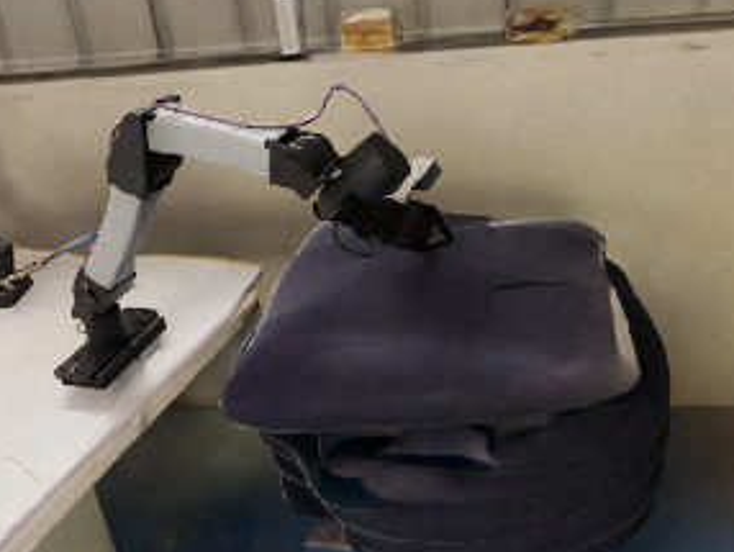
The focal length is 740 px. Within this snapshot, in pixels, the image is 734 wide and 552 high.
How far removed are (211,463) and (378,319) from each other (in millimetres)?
1316

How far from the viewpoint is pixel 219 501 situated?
202.0 cm

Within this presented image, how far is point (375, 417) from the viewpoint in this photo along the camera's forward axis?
35.97 inches

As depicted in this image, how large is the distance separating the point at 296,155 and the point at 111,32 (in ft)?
4.108

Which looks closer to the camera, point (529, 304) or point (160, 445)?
point (529, 304)

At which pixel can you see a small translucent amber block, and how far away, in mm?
(535, 21), 1691 mm

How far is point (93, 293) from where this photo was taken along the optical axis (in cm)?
117.8

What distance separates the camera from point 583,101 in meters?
1.757

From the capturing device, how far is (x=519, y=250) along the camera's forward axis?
3.469 ft

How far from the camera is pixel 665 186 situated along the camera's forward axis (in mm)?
1832

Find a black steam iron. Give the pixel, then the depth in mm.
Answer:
(6, 283), 1491 mm

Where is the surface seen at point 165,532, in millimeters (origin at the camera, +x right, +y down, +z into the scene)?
(-506, 646, 1949)

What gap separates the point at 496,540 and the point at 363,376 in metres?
0.286

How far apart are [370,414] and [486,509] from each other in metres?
0.199

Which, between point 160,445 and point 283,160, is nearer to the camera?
point 283,160

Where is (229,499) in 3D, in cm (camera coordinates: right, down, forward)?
(-36.0, 58.7, 202.4)

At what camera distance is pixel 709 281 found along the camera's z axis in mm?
1942

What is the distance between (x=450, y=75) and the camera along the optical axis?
69.79 inches
